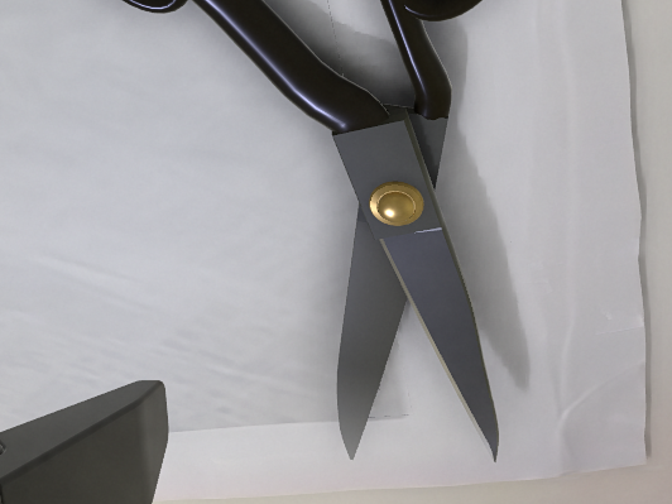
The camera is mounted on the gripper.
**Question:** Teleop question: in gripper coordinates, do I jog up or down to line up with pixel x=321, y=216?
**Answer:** down

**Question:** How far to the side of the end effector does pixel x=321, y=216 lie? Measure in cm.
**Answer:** 2.9 centimetres to the left

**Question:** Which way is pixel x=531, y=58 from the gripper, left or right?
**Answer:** right

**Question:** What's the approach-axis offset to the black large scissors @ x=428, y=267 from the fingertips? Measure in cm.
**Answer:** around 17.1 centimetres

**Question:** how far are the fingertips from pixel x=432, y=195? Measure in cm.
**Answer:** around 16.3 centimetres

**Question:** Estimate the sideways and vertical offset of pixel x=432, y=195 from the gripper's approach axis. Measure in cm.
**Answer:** 0.8 centimetres to the right, 2.5 centimetres down

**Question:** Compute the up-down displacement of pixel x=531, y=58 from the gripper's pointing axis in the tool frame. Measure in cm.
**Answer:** 1.9 centimetres up

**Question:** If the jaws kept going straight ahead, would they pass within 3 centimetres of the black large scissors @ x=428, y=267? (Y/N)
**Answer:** N

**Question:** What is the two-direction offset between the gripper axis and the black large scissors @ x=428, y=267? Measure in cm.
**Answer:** 0.8 centimetres to the right, 5.5 centimetres down

